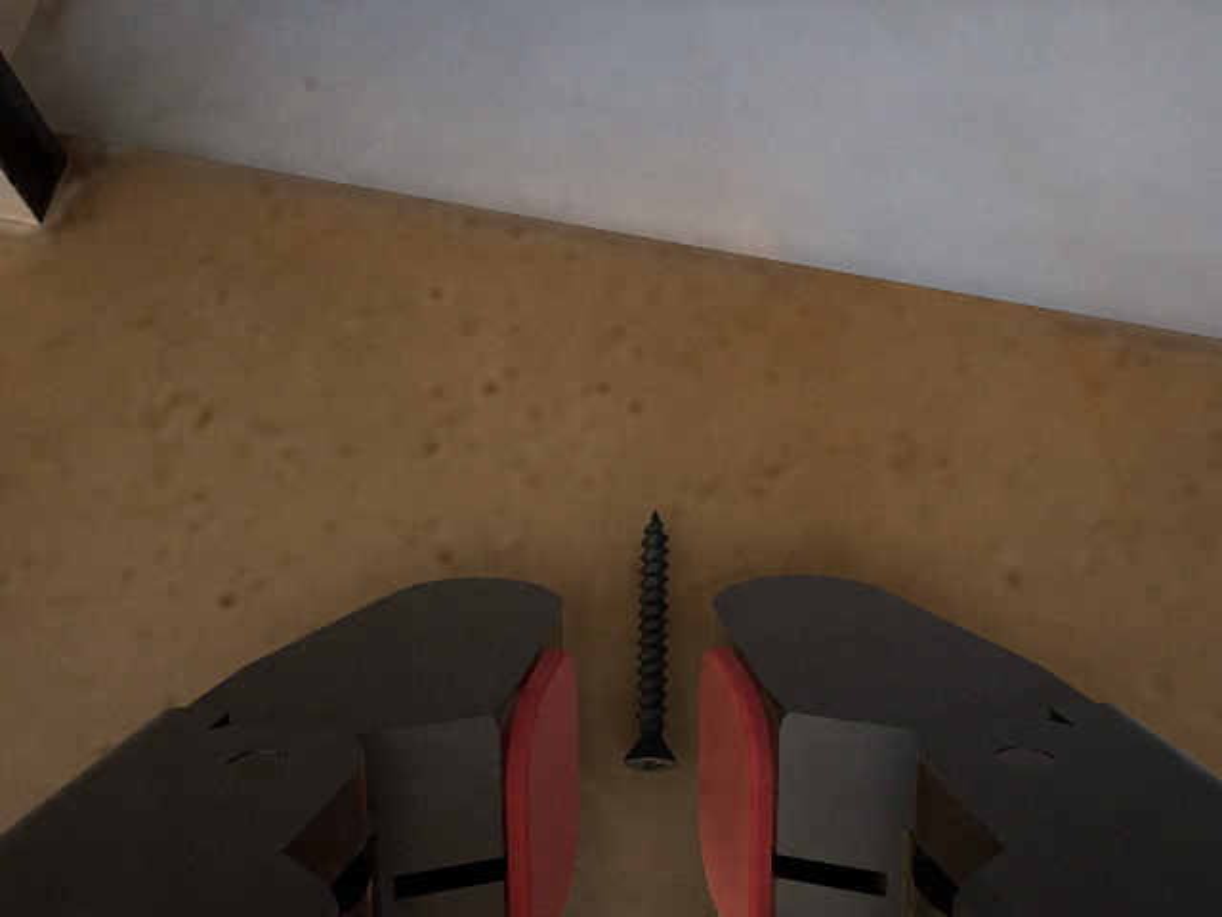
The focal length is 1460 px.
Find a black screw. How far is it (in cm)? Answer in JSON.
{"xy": [648, 715], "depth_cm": 22.3}
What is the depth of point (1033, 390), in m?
0.249
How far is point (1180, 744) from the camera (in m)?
0.226
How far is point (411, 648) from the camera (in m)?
0.180
